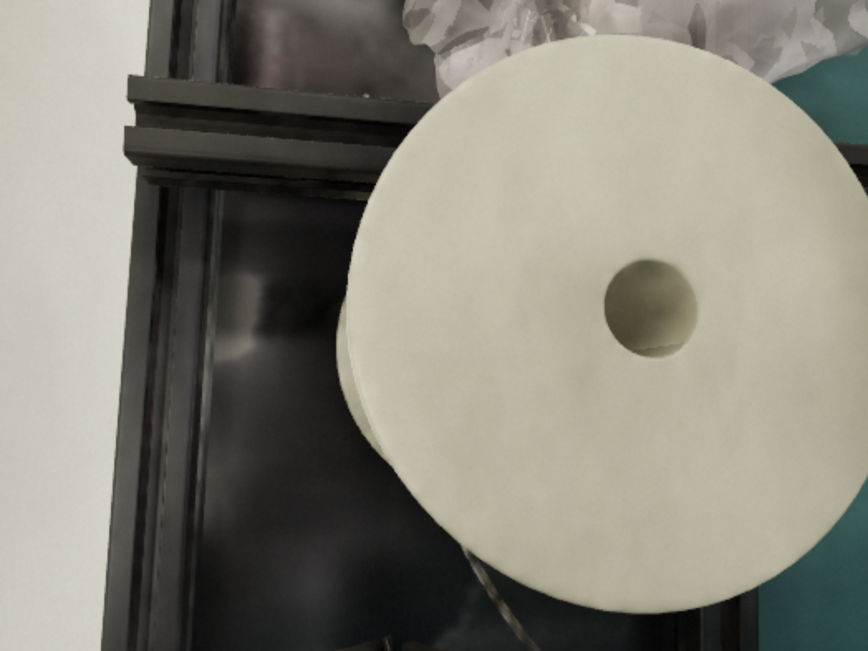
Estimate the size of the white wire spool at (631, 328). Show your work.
Actual span ≈ 9.9 cm
Edges: (422, 119), (831, 528)
Span in pixels = √((831 - 422)² + (528 - 119)²) = 578 px
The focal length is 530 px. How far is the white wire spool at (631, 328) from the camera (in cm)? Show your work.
Depth = focal length · actual span / span in pixels = 530 · 9.9 / 578 = 9.1 cm
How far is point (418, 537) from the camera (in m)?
0.170
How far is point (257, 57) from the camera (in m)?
0.173
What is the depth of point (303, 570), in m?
0.164
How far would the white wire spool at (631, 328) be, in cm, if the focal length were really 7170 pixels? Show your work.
Depth = focal length · actual span / span in pixels = 7170 · 9.9 / 578 = 122.8 cm
